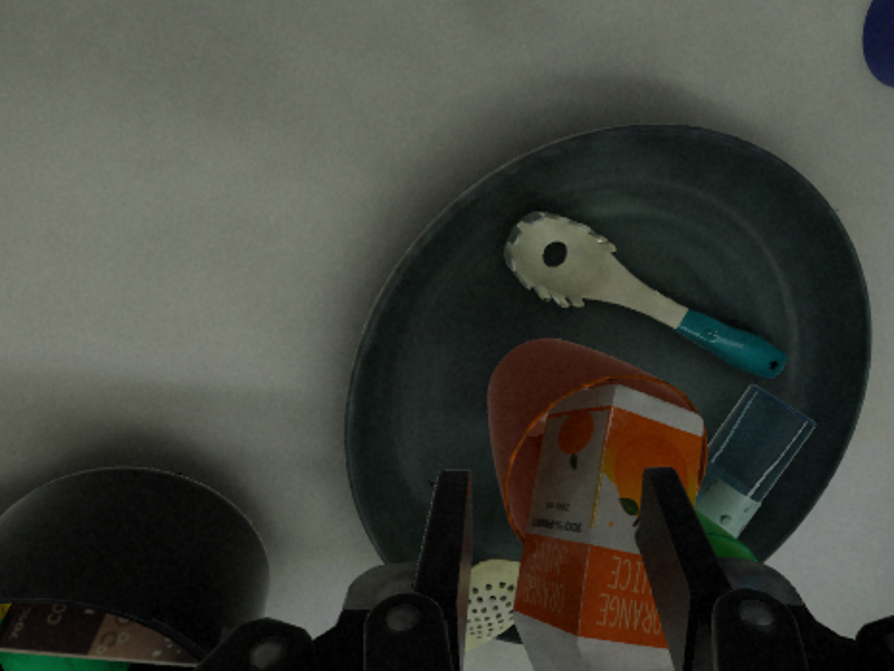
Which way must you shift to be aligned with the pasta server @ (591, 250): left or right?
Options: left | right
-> right
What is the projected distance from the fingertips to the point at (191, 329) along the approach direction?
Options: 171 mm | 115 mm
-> 115 mm
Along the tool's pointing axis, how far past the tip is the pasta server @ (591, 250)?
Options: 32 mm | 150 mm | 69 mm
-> 150 mm
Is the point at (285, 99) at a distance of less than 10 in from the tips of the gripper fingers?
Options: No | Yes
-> Yes
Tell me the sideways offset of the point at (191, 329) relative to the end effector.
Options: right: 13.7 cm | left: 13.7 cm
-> left: 13.7 cm
